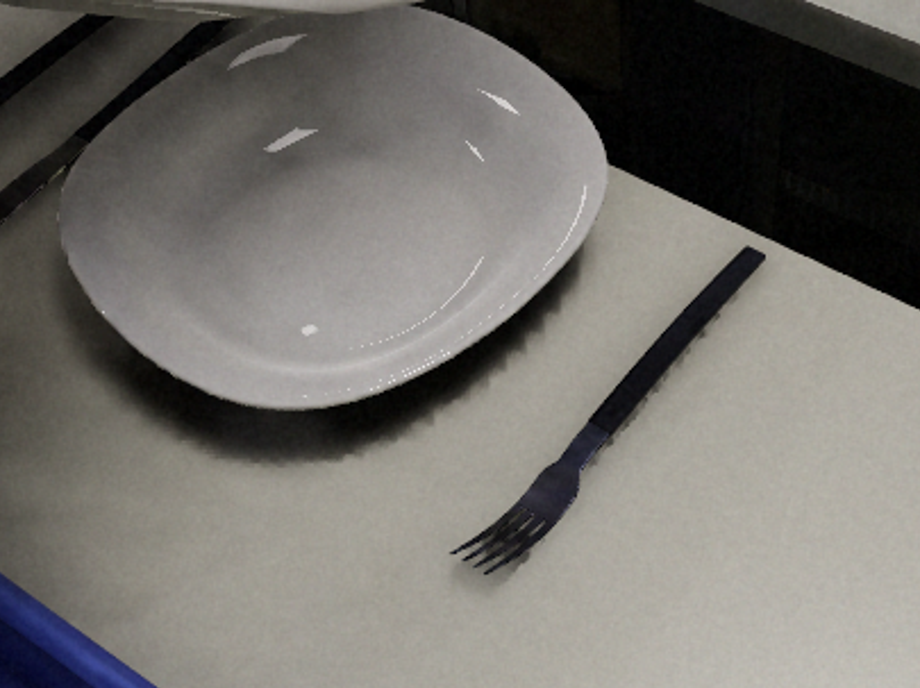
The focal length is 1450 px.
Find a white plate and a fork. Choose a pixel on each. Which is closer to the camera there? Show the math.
White plate: pixel (282, 148), depth: about 65.8 cm
Fork: pixel (605, 423), depth: about 55.9 cm
Depths: 55.9 < 65.8
Answer: fork
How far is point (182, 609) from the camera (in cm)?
54.5
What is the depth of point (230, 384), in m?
0.55
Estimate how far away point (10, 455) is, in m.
0.59
